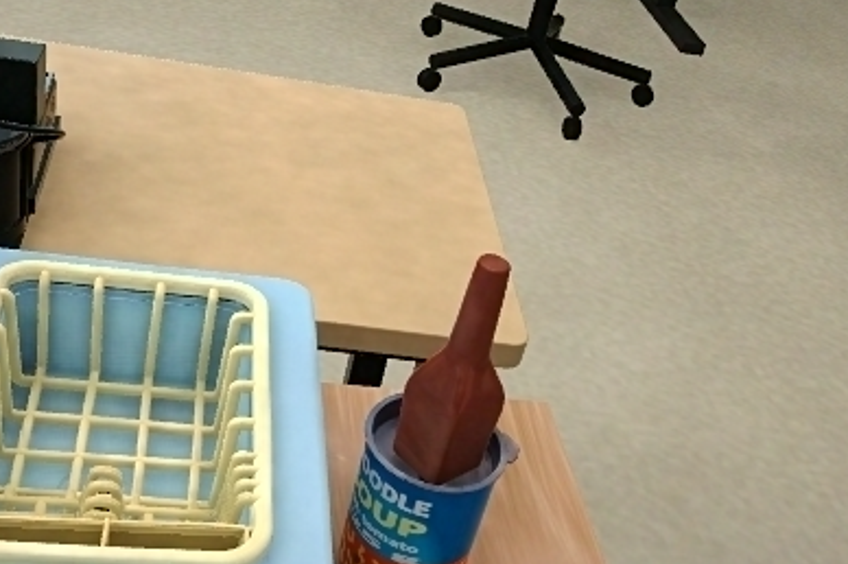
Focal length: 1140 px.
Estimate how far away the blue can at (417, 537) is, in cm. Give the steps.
True size ≈ 5.9 cm
Edge pixels: (347, 516), (469, 554)
Apparent size = √((469 − 347)² + (554 − 516)²) = 128 px
Distance = focal length × true size ÷ apparent size = 1140 × 5.9 ÷ 128 = 52.5 cm
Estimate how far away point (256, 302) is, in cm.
56.0
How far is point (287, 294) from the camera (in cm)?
58.5
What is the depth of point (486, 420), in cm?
49.8
